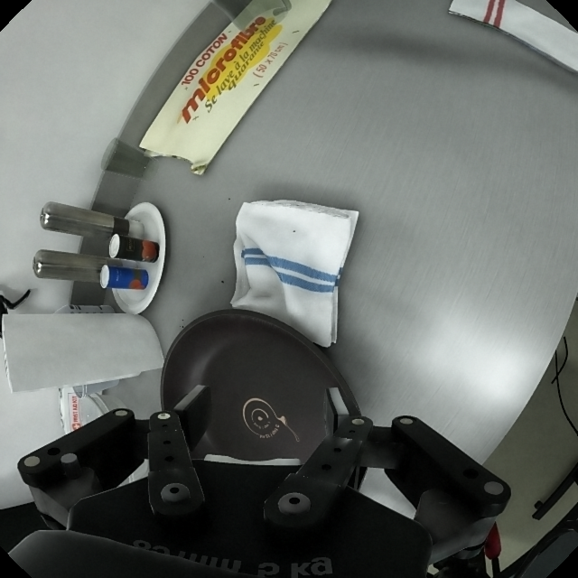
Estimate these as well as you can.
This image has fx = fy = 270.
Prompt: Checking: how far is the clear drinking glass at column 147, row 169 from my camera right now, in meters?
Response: 0.458 m

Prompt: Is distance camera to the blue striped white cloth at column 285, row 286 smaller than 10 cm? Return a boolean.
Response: false

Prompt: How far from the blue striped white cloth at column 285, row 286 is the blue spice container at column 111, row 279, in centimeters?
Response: 32.7 cm

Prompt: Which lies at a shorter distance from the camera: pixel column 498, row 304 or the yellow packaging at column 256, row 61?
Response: pixel column 498, row 304

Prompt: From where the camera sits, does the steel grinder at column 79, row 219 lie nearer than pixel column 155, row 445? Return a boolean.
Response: false

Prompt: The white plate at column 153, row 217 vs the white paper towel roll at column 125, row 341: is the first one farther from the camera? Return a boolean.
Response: true

